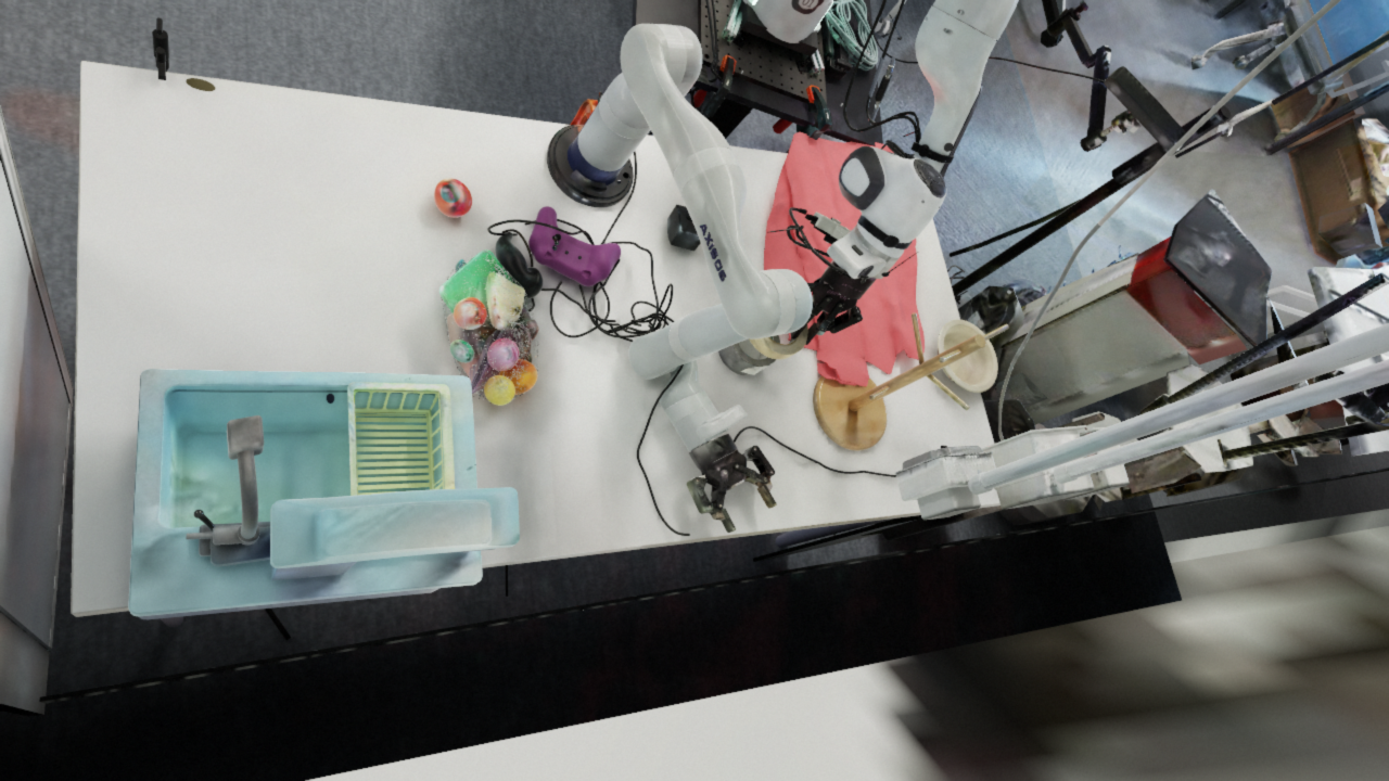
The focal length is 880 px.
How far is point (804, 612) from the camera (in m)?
2.33
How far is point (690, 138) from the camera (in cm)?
121.9
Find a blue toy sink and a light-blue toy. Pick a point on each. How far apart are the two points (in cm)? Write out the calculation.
Blue toy sink: at (263, 514), depth ≈ 114.0 cm
Light-blue toy: at (450, 485), depth ≈ 116.4 cm
Offset across the image ≈ 23.9 cm
Depth offset = 116.4 − 114.0 = 2.4 cm
Straight-line distance = √(offset across the image² + depth offset²) = √(23.9² + 2.4²) = 24.0 cm
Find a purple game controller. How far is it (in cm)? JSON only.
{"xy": [589, 267], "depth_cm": 144.0}
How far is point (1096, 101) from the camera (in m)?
1.62
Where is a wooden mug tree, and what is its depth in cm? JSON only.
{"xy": [851, 411], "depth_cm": 164.3}
